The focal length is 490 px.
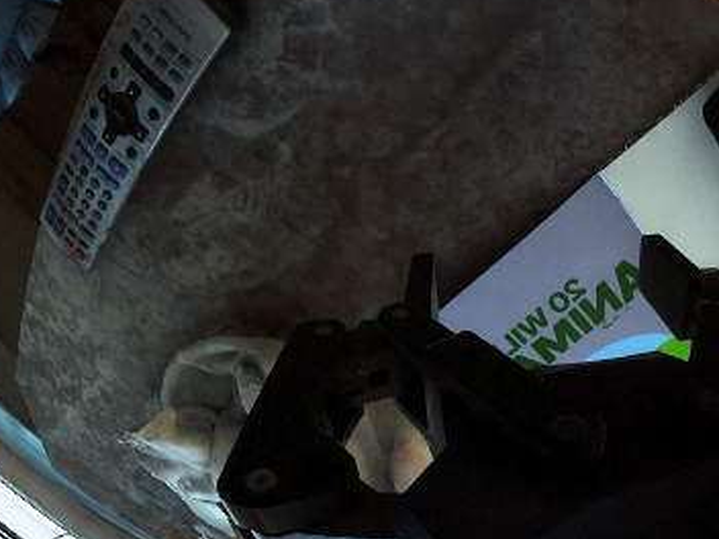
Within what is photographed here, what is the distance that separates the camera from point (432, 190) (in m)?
0.24

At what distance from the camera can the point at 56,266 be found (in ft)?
1.01

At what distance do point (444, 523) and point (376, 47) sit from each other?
0.674 feet

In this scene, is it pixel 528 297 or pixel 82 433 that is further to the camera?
pixel 82 433

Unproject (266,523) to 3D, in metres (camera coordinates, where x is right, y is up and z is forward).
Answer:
(-0.016, -0.041, 0.072)

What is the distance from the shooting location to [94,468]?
0.42 m

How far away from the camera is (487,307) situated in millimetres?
247

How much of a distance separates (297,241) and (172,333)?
4.66 inches

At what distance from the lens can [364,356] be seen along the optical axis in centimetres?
11.5

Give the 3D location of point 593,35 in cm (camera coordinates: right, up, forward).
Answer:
(10.8, 11.0, 19.3)

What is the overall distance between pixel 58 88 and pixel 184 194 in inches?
34.31

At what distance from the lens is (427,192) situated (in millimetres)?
242

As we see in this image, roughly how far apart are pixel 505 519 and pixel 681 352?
0.855ft

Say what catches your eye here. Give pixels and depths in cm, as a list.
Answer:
- grey remote control (178, 15): 19.5 cm

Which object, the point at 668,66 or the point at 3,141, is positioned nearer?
the point at 668,66

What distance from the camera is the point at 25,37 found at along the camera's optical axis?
0.35 m

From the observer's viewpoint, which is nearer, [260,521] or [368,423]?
[260,521]

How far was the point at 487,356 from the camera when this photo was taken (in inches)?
3.56
